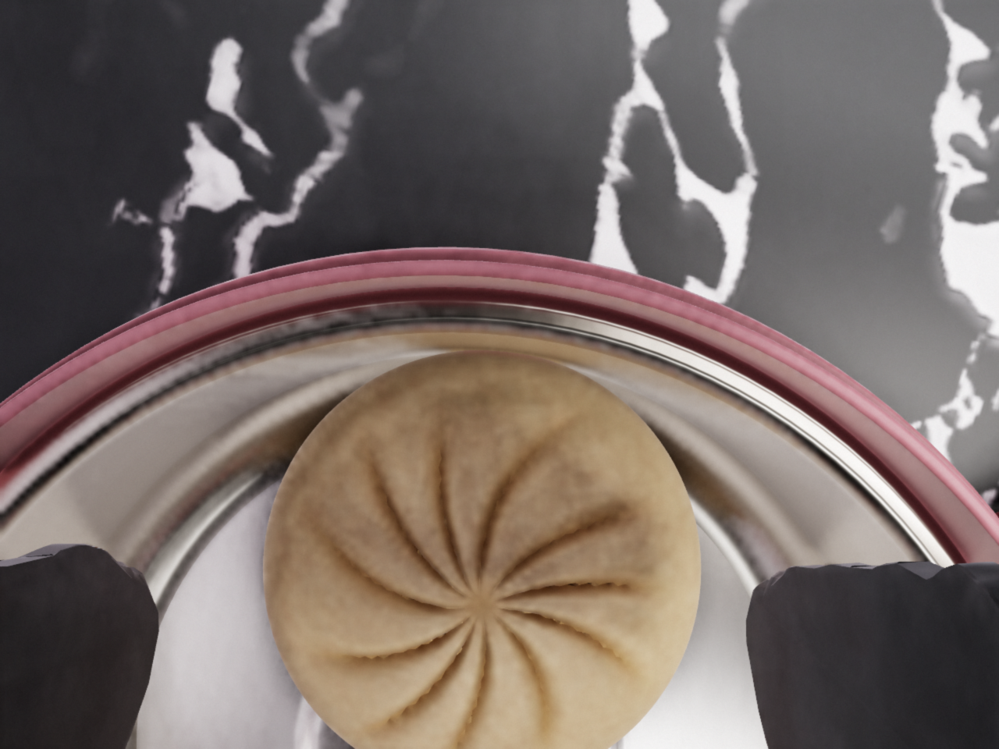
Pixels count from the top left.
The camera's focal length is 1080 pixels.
To center the spot at (821, 456) on the tool axis, the gripper moves 1.6 inches right and 0.2 inches up.
In the pointing direction, the distance still to close between the jaws and the beige round bun at pixel (437, 544) is 0.6 inches.
I need to move sideways to line up with the spot at (718, 601), and the move is 1.6 inches right.
The left-right offset of the spot at (481, 278) with respect to the end effector is 0.2 inches right.
The gripper's remaining advance to be level with the spot at (821, 456) is 0.4 inches.
The forward offset of the spot at (481, 278) from the gripper's fingertips along the tool axis is 0.5 inches.
